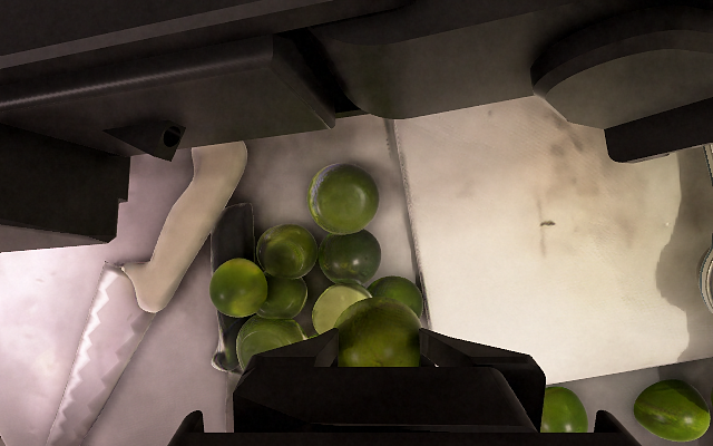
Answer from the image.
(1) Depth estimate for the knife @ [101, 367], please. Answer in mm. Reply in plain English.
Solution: Seen from the camera, the knife @ [101, 367] lies at a depth of 293 mm.
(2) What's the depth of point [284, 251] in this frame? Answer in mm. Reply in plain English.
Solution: The distance from the camera to point [284, 251] comes out to 263 mm.
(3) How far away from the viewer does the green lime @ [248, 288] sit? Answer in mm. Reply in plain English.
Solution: Relative to the camera, the green lime @ [248, 288] sits at a depth of 245 mm.
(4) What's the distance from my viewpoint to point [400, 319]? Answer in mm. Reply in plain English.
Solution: Looking through the camera, point [400, 319] is about 167 mm away.
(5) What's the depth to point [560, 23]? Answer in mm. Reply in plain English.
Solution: The depth of point [560, 23] is 91 mm.
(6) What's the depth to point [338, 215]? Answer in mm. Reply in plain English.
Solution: Point [338, 215] has a depth from the camera of 248 mm.
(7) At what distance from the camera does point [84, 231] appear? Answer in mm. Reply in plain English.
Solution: The distance from the camera to point [84, 231] comes out to 155 mm.
